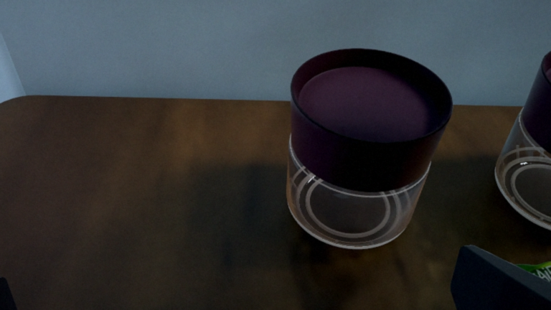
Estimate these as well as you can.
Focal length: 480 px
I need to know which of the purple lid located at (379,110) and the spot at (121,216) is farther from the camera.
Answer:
The spot at (121,216).
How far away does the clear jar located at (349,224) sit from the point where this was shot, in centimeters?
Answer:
Approximately 29.3 cm.
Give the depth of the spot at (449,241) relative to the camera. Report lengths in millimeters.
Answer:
It's roughly 327 mm from the lens.
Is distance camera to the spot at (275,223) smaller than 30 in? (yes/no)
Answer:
Yes
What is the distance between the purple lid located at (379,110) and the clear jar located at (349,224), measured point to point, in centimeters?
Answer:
About 7.2 cm.
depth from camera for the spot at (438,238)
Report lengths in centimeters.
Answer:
32.9 cm from the camera.
